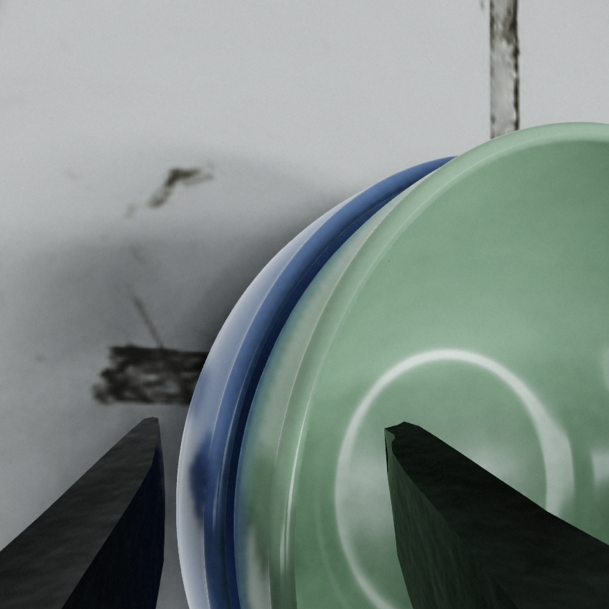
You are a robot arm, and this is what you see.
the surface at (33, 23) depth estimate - 16.3 centimetres.
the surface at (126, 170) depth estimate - 17.1 centimetres.
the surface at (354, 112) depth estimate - 20.4 centimetres.
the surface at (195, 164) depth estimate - 17.9 centimetres.
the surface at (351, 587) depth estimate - 15.4 centimetres.
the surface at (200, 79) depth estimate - 18.2 centimetres.
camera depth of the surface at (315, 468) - 15.3 centimetres.
